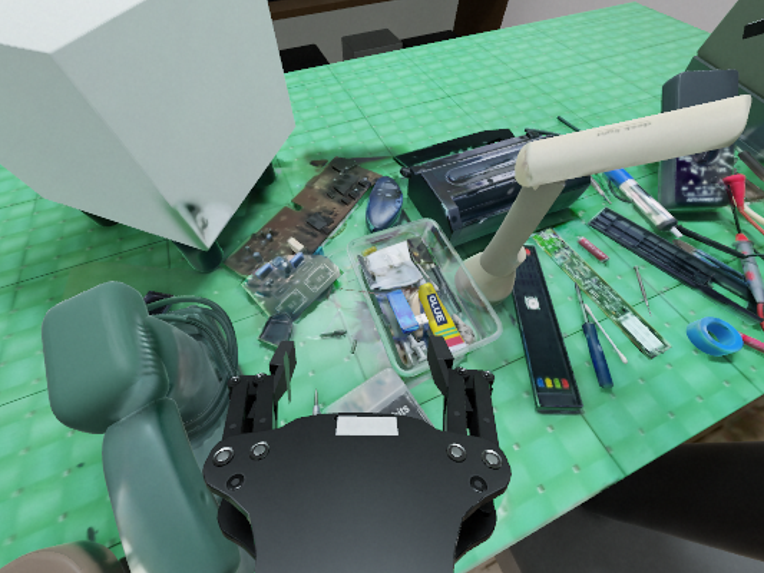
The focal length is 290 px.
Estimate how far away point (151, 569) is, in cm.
14.9
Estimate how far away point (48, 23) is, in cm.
19.0
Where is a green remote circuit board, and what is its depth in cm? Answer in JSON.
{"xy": [612, 301], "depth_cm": 35.6}
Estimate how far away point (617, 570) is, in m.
0.570
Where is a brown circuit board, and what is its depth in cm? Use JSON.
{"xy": [337, 199], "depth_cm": 43.9}
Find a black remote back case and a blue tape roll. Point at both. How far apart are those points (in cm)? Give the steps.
Black remote back case: at (700, 282), depth: about 36.7 cm
Blue tape roll: at (727, 335), depth: about 32.3 cm
Difference across the image: about 6.2 cm
Depth difference = 36.7 - 32.3 = 4.4 cm
Straight-line distance = sqrt(difference across the image^2 + depth difference^2) = sqrt(6.2^2 + 4.4^2) = 7.6 cm
